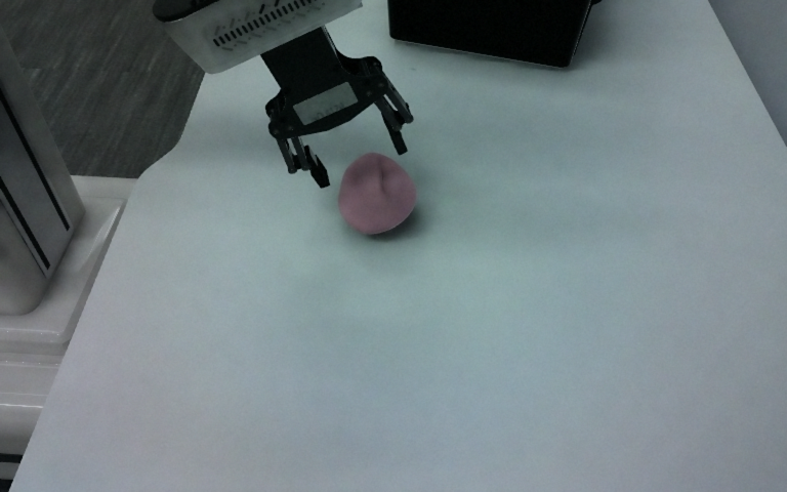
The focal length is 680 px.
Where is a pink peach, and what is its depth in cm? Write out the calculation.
Location: (388, 201)
Endpoints: (346, 223), (401, 168)
Size in pixels = sqrt((401 - 346)^2 + (223 - 168)^2) = 78 px
Physical size ≈ 6.5 cm
Depth = focal length * physical size / size in pixels = 680 * 6.5 / 78 = 56.7 cm
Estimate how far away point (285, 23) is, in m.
0.328
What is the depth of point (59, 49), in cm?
203.6
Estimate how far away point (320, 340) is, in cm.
49.5
